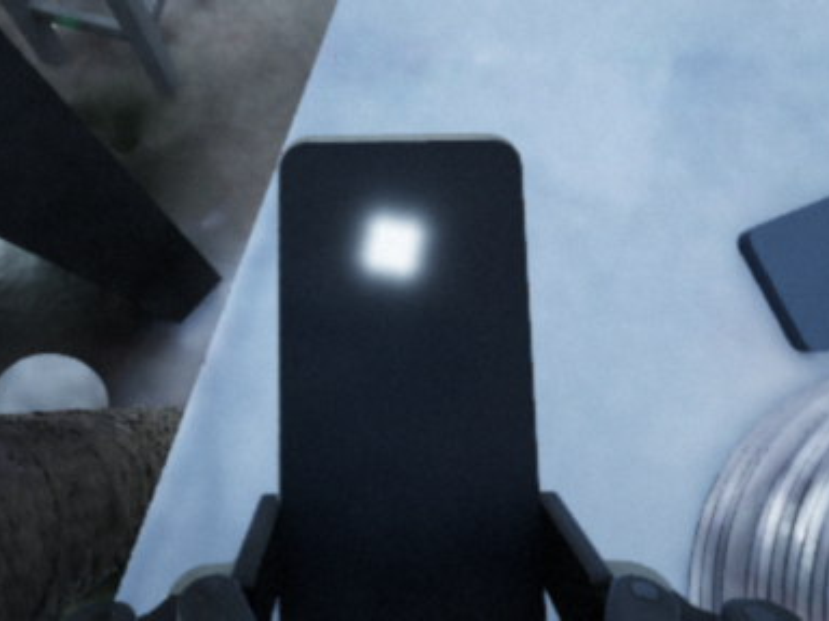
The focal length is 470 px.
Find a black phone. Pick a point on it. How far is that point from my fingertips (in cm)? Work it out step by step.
Where the fingertips would meet: pixel (406, 504), depth ~ 14.7 cm
Black phone: pixel (396, 533), depth ~ 12.9 cm
Forward = object depth - fingertip depth = 12.9 - 14.7 = -1.8 cm
Right of the fingertips ~ -0.4 cm
Down from the fingertips ~ 0.0 cm
Total distance = sqrt(forward**2 + right**2 + down**2) = sqrt((-1.8)**2 + (-0.4)**2 + 0.0**2) = 1.8 cm
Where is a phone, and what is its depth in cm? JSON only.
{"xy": [823, 261], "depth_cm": 22.3}
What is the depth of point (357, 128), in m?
0.243
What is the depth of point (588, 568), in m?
0.103
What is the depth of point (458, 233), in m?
0.138
